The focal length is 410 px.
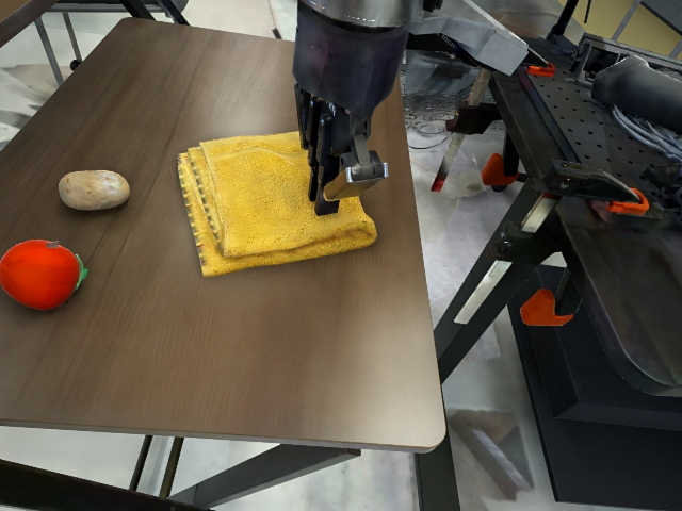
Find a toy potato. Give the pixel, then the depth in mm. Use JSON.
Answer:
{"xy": [77, 193], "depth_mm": 371}

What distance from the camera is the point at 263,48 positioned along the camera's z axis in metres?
0.66

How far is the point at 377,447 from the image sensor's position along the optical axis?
303 millimetres

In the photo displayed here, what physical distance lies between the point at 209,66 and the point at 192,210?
0.989 ft

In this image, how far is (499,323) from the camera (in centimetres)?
124.8

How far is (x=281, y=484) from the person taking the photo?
0.89 m

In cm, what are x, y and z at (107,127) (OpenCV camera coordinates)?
(-27.3, -15.0, 48.1)

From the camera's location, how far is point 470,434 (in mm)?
1018

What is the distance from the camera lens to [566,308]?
1.641ft

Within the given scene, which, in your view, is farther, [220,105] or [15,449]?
[15,449]

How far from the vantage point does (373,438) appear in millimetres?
299

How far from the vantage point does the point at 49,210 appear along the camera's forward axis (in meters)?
0.39

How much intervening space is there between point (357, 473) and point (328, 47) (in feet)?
3.02

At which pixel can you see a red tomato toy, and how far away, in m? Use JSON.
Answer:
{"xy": [43, 276], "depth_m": 0.302}

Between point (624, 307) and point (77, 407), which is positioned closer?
point (77, 407)

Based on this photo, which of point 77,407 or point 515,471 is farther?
point 515,471

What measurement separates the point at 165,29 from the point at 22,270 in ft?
1.70

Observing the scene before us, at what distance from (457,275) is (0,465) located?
1213 mm

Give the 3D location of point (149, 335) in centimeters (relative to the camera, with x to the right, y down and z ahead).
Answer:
(-15.1, 6.4, 32.6)

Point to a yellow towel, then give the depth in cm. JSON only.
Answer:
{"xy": [254, 198], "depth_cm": 41.6}
